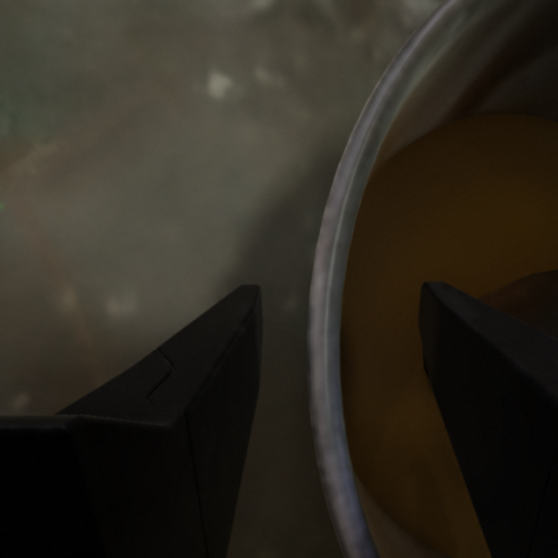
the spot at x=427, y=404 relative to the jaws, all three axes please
right 30mm, down 47mm, forward 25mm
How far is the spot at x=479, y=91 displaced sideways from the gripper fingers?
right 42mm
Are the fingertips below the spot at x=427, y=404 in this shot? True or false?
false
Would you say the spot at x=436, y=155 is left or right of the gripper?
right
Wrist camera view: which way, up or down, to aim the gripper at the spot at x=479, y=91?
up
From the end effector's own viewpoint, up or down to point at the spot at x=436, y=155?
up
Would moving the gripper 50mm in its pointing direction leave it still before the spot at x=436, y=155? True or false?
true
